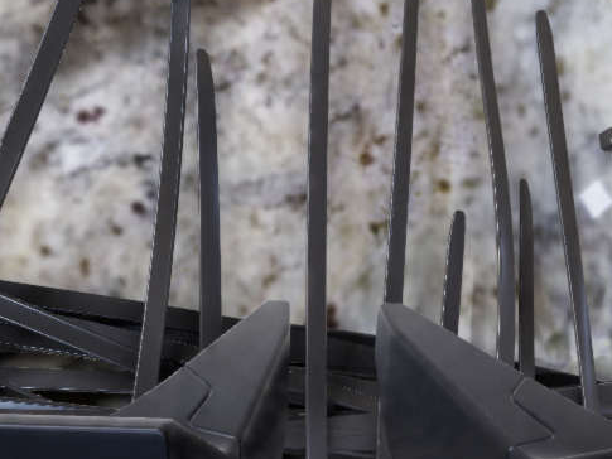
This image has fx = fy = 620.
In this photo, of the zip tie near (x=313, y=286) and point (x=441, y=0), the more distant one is point (x=441, y=0).
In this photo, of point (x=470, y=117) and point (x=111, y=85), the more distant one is point (x=470, y=117).
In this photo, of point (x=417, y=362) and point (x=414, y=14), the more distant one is point (x=414, y=14).
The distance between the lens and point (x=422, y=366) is 3.2 inches.
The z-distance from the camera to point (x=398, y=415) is 3.6 inches.
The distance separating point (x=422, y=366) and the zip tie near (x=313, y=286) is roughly 2.4 inches.
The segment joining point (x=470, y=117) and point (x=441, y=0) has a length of 1.4 inches.
